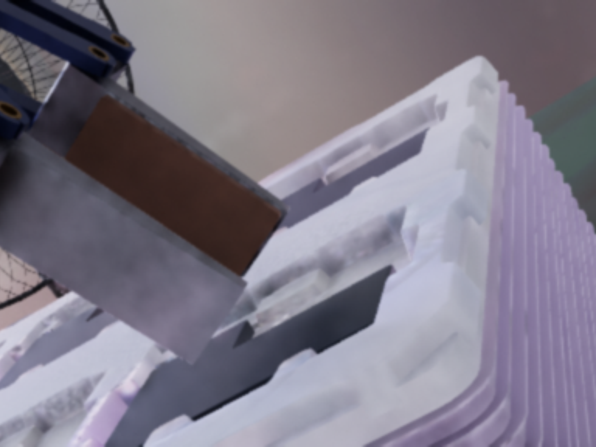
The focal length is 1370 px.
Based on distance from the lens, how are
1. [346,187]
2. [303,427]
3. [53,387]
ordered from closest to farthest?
[303,427] < [53,387] < [346,187]

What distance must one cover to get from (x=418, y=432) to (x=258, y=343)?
8.5 centimetres

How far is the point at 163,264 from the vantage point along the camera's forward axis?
0.291m

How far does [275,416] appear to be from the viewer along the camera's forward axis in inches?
10.53

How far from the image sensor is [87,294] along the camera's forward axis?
295mm

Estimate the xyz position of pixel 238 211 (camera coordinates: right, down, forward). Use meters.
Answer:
(-0.015, -0.003, 0.342)

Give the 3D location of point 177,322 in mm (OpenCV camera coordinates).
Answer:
(-26, 21, 295)

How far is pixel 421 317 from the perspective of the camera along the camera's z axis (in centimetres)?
26.8

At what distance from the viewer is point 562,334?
354mm

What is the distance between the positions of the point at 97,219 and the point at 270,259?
11.4 cm

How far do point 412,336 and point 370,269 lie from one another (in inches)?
3.77

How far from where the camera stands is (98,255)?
0.291 meters

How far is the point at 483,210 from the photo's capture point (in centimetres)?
34.2

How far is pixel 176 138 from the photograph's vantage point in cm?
34.2

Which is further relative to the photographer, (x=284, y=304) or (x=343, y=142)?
(x=343, y=142)

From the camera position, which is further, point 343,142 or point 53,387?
point 343,142

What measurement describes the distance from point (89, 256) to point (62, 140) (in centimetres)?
6.4

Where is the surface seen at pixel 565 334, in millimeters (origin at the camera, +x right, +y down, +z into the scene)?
(69, 29, 353)

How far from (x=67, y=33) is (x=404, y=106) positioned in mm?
189

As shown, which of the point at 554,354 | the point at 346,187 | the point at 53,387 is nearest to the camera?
the point at 554,354

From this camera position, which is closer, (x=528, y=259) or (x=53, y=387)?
(x=528, y=259)

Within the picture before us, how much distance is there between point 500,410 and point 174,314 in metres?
0.075

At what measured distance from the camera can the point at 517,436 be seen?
0.263 meters
